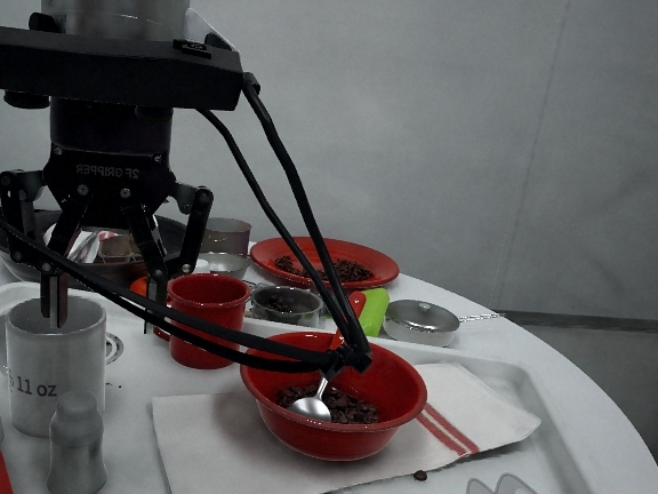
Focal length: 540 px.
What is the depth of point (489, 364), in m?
0.61
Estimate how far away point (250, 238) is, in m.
1.20
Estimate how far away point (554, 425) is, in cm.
49.4
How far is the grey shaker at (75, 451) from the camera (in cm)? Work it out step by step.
True span ≈ 3.6 cm
Edge pixels: (51, 451), (102, 451)
Apparent span = 102 - 51 = 51 px
Distance = focal length · true span / apparent span = 540 · 3.6 / 51 = 38.1 cm
